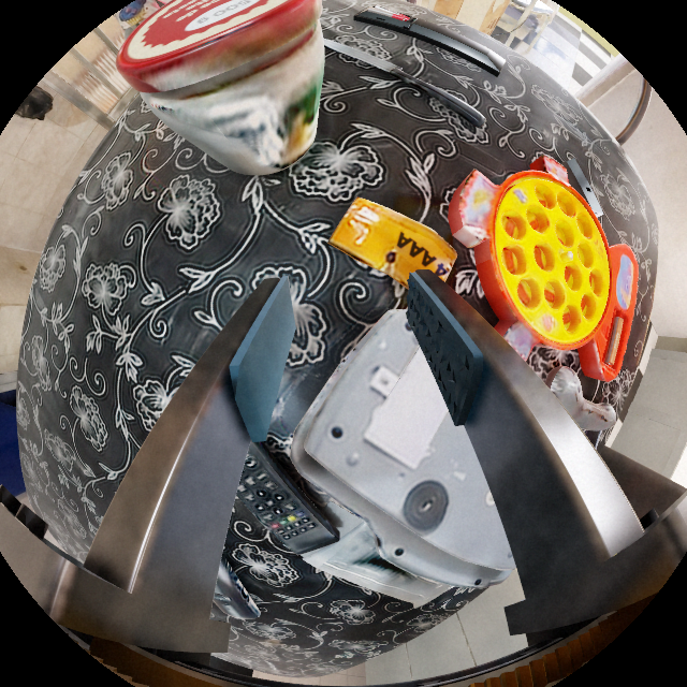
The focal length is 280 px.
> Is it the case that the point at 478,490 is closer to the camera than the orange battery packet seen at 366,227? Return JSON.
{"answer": true}
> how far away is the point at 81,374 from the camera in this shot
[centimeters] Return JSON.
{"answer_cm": 19.2}
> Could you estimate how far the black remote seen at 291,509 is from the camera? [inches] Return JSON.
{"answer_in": 6.9}
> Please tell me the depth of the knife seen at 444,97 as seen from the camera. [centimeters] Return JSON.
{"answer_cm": 16.2}
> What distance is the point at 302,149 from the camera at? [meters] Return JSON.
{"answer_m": 0.161}
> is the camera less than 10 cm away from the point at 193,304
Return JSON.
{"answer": false}
